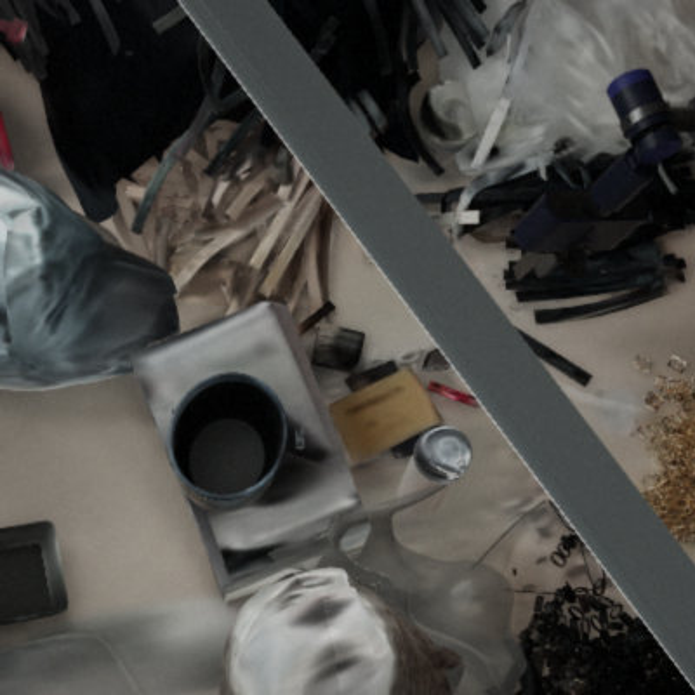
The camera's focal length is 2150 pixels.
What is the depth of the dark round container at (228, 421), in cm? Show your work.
Real span ≈ 16.9 cm
Edges: (194, 502), (256, 379)
Span in pixels = √((256 - 194)² + (502 - 379)²) = 138 px
Depth = focal length · real span / span in pixels = 2150 · 16.9 / 138 = 263.3 cm
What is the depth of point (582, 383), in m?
2.967
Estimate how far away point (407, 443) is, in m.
2.875
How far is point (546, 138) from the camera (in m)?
3.013
